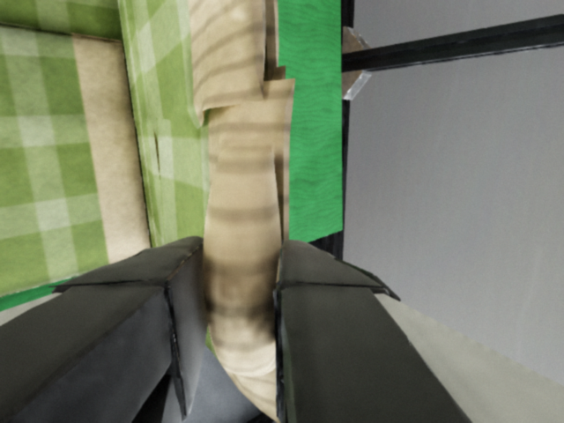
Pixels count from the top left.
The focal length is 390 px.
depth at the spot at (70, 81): 7.5 in.
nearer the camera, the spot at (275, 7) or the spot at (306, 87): The spot at (275, 7).
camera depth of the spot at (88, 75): 7.7 in.
